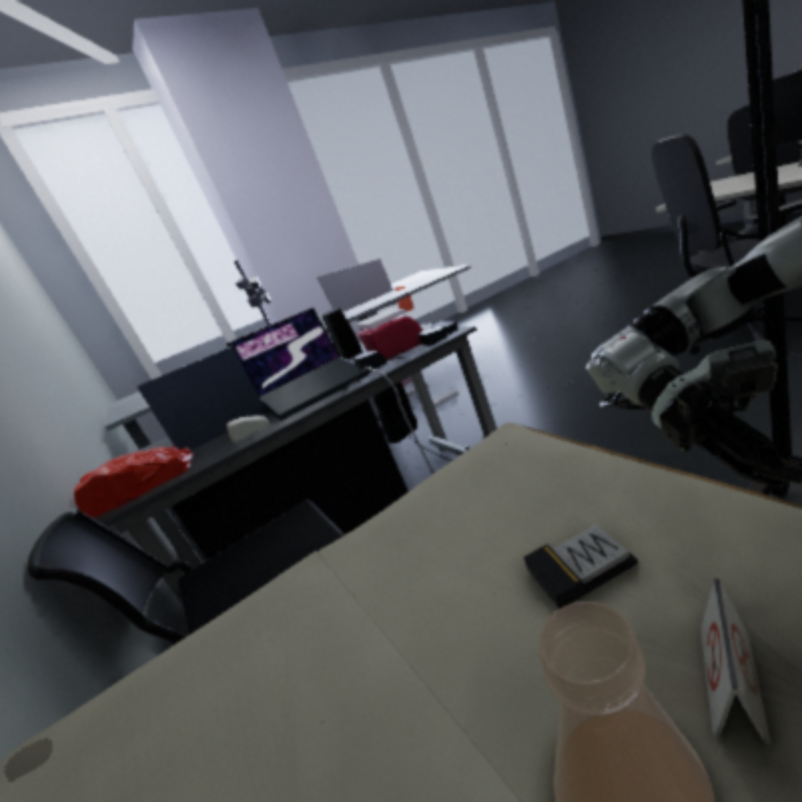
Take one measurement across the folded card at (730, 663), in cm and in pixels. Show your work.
Physical size ≈ 3.7 cm
Edges: (705, 668), (753, 659)
Size in pixels = √((753 − 705)² + (668 − 659)²) = 49 px
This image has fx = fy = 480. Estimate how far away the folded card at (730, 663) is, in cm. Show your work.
Depth = focal length × physical size ÷ size in pixels = 480 × 3.7 ÷ 49 = 36.2 cm
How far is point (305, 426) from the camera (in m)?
1.57
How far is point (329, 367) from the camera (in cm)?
181.4
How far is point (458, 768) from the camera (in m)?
0.38
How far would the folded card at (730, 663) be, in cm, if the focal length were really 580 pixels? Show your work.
Depth = focal length × physical size ÷ size in pixels = 580 × 3.7 ÷ 49 = 43.8 cm
